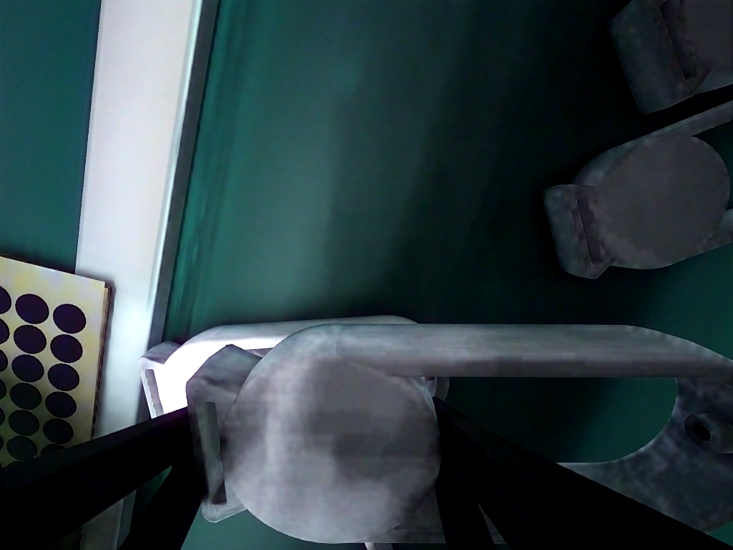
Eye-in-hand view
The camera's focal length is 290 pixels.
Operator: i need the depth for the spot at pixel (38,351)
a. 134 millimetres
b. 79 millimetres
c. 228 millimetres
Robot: a
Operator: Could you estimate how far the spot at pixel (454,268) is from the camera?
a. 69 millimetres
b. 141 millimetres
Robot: b
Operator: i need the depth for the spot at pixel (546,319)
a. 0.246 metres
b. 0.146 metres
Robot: b
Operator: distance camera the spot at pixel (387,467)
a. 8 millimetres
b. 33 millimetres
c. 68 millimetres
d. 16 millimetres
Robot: c
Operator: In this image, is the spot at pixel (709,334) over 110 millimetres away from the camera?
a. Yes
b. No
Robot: a
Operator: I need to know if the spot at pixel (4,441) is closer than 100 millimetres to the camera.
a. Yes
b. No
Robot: b
